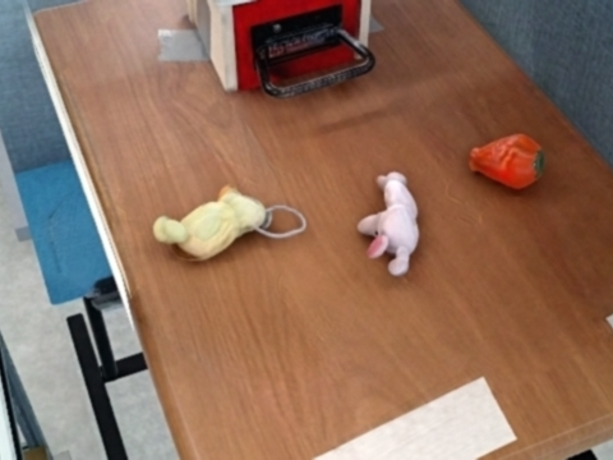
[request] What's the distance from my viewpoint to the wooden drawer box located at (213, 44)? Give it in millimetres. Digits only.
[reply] 793
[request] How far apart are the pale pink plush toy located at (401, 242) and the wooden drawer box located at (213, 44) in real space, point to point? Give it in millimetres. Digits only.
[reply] 265
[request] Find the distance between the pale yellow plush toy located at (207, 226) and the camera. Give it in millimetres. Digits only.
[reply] 654
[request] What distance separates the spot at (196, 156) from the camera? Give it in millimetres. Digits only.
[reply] 741
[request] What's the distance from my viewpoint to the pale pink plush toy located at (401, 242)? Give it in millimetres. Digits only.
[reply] 656
